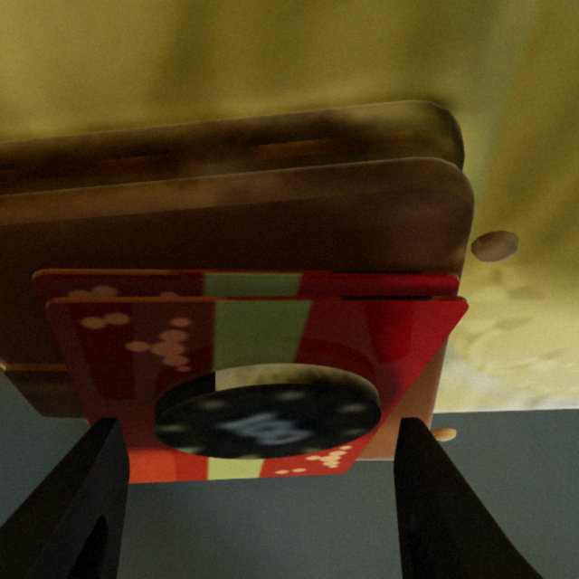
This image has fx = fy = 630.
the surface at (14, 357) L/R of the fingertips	left
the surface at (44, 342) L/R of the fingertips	left
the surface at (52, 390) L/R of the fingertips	left
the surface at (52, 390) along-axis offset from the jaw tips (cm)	1.0
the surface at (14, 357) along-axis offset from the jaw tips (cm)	0.7
